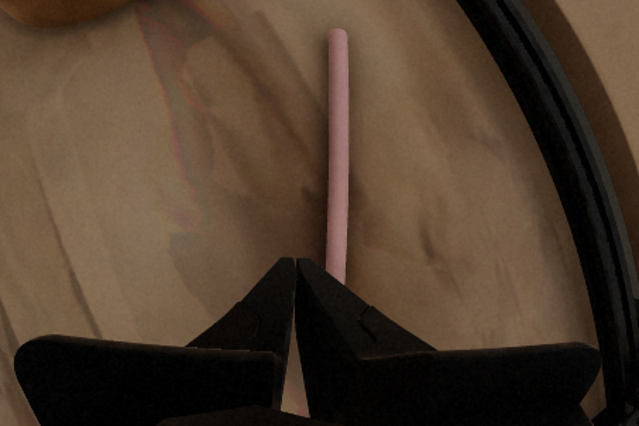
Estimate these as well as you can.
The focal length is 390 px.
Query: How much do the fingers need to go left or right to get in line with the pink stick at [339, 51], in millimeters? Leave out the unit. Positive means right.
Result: +24
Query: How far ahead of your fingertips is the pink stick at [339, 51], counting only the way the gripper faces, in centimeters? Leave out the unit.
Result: 8.2
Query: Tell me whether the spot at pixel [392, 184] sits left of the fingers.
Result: no
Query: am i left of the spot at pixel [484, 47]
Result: yes
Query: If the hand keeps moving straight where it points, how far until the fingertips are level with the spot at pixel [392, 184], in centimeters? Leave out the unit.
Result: 6.2
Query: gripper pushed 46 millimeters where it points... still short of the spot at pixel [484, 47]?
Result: yes
